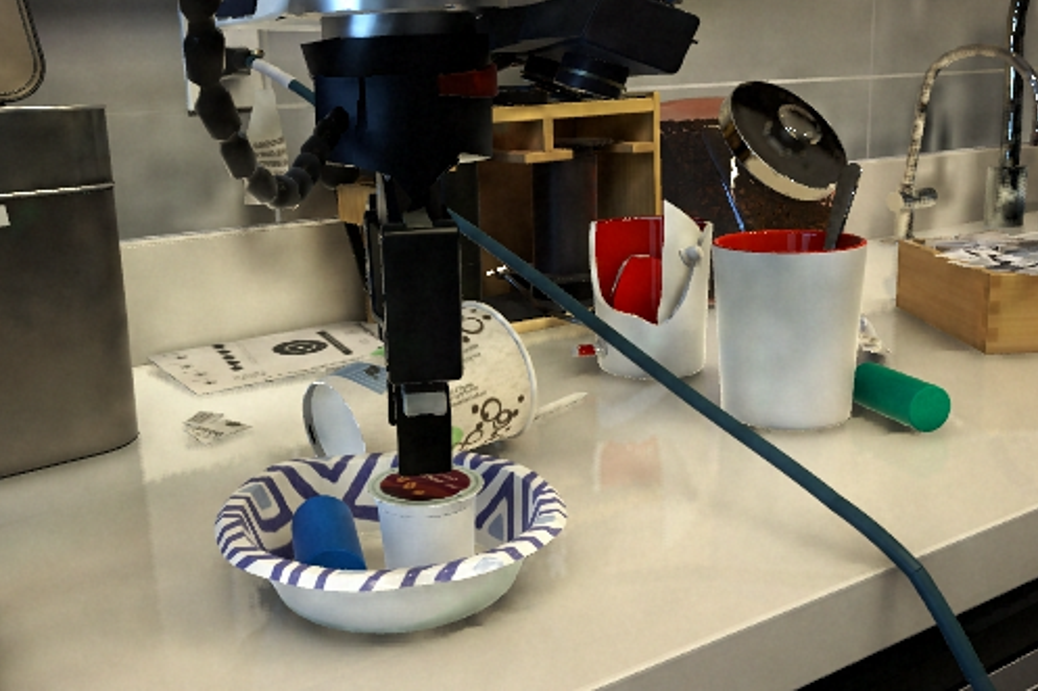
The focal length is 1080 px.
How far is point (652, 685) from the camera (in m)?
0.401
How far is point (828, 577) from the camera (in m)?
0.460
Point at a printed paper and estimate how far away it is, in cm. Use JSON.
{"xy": [224, 362], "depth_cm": 86.2}
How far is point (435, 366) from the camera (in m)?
0.389
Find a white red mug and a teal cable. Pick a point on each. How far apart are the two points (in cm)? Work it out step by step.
White red mug: pixel (803, 328), depth ≈ 62.6 cm
Teal cable: pixel (612, 339), depth ≈ 59.1 cm
Offset in the image plane ≈ 11.7 cm
Depth offset = 62.6 − 59.1 = 3.5 cm
Straight-line distance = √(offset in the image plane² + depth offset²) = √(11.7² + 3.5²) = 12.2 cm
